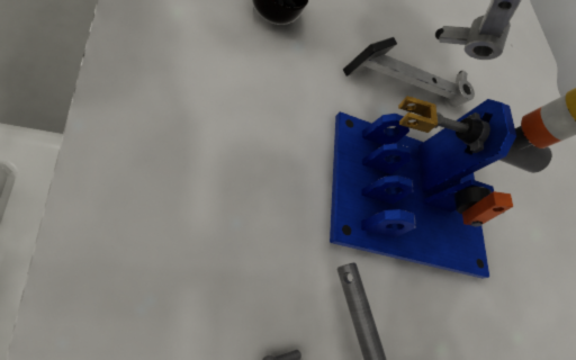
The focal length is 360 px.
Which one is more distant from the lens: the throttle pedal located at (492, 24) or the spot at pixel (224, 54)?
spot at pixel (224, 54)
Estimate the distance from the camera to the yellow white orange cylinder located at (557, 124). (in millimetres) Digits only.
233
Check which of the brake pedal located at (421, 79) and the shaft located at (359, 314) is farther from the camera.
brake pedal
Along the viewing direction, how far away is the spot at pixel (239, 179)? (in millimetres) Digits only.
256
Estimate how far from the lens the spot at pixel (99, 27) is. (in millimetres) Digits only.
259
